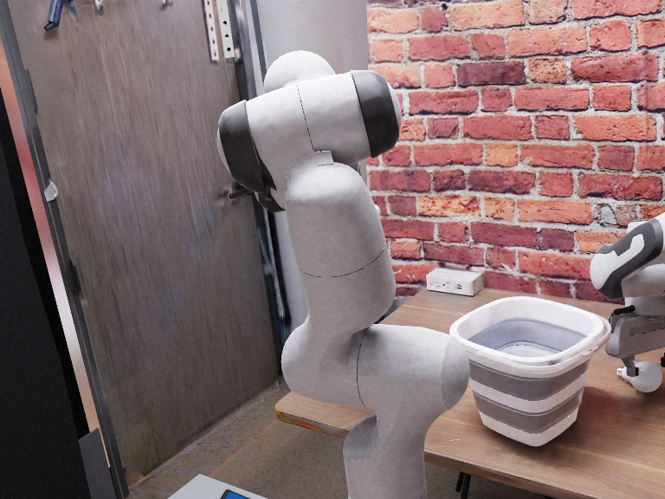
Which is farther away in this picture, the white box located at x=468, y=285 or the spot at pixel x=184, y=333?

the spot at pixel x=184, y=333

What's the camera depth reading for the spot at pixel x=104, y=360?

about 8.9 feet

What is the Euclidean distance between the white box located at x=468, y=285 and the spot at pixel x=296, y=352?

about 3.6 feet

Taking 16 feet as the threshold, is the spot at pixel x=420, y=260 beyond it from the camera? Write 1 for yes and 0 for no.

0

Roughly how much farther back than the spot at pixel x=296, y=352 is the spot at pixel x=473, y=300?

about 3.3 feet

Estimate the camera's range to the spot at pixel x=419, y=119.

about 6.7 feet

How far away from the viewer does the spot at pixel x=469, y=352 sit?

about 4.5 feet

